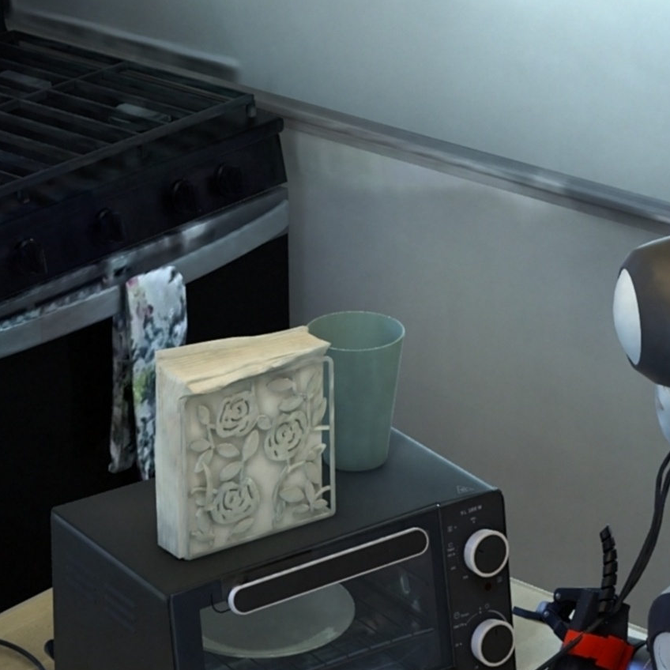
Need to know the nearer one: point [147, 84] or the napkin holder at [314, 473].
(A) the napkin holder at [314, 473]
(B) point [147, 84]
(A) the napkin holder at [314, 473]
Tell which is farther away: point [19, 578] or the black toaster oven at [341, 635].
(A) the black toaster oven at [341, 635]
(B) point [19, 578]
(B) point [19, 578]
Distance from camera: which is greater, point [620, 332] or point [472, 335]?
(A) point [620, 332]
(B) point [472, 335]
(B) point [472, 335]
